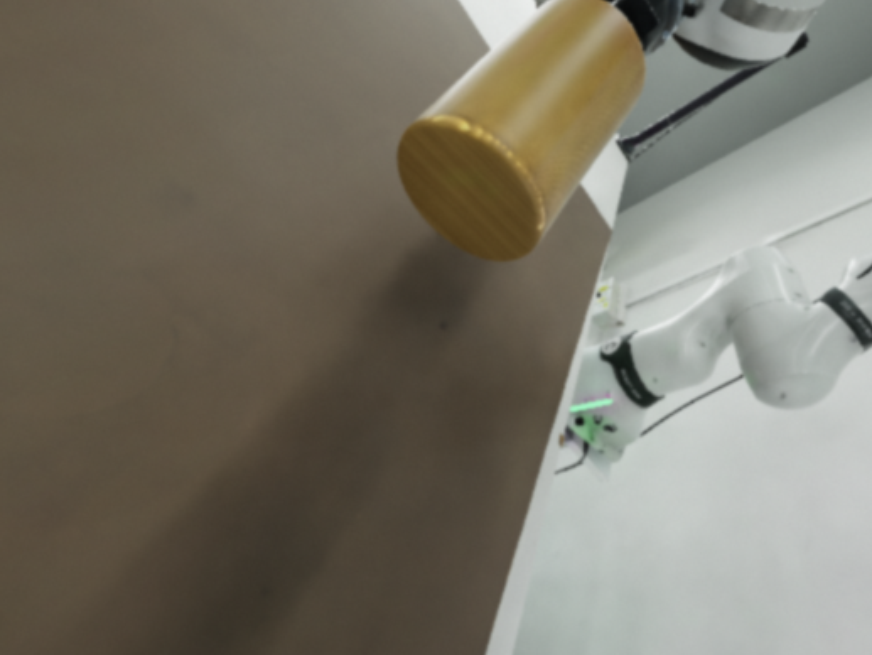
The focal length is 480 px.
Judging by the image, how wide do you think the brown bamboo cup at (489, 152) is in metres? Number only. -> 0.073
Measure longest side of the brown bamboo cup at (489, 152). Report lengths in metres. Number only. -> 0.150
What's the distance from my viewpoint to the brown bamboo cup at (489, 152) in metres? Number only. -> 0.196
